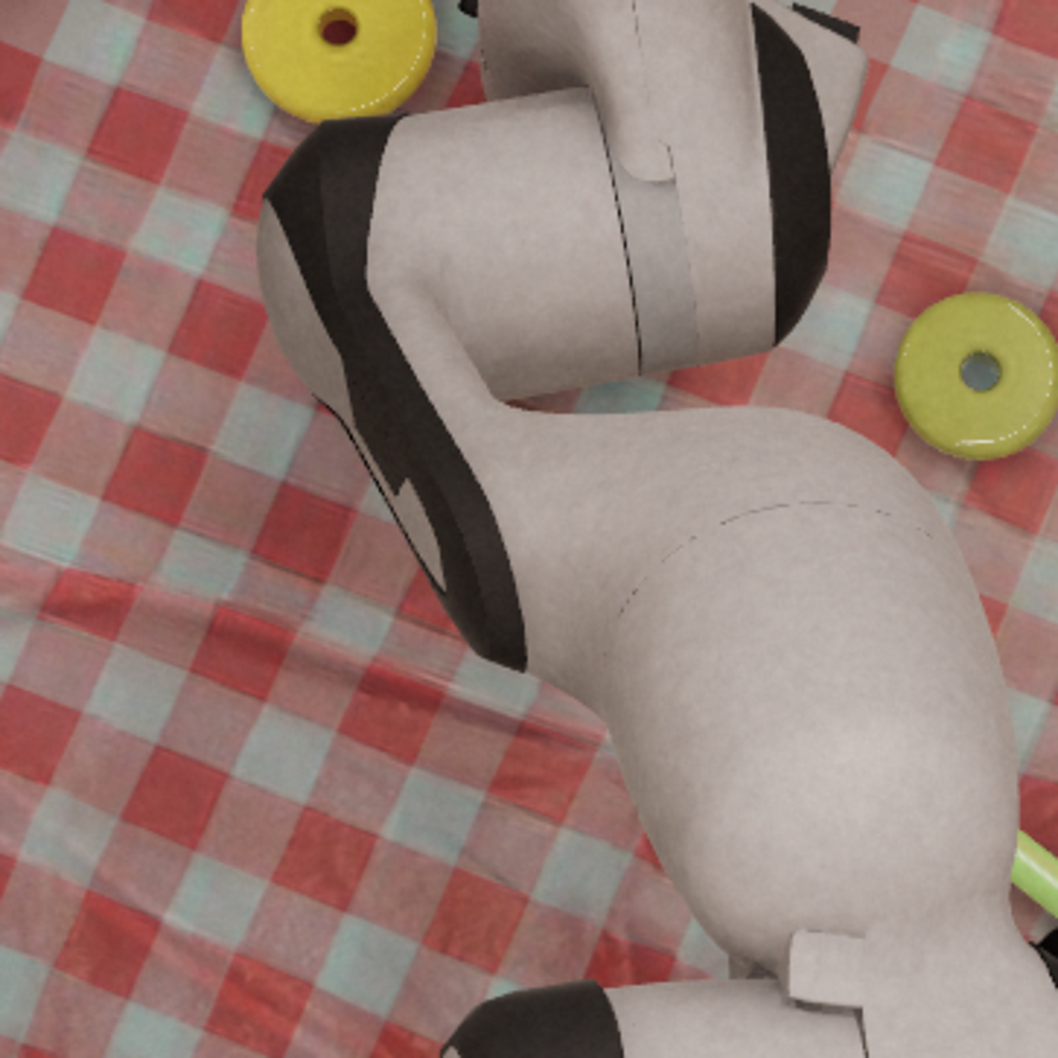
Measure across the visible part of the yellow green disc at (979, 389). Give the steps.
Real size ≈ 6.7 cm
Edge pixels: (979, 291), (979, 459)
Apparent size = 459 - 291 = 168 px
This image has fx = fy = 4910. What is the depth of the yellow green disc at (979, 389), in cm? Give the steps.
Distance from the camera = focal length · real size / apparent size = 4910 · 6.7 / 168 = 195.8 cm
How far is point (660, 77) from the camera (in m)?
1.539
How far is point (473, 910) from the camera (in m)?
1.865
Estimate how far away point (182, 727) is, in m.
1.874
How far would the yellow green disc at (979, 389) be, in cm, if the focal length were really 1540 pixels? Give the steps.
Distance from the camera = focal length · real size / apparent size = 1540 · 6.7 / 168 = 61.4 cm
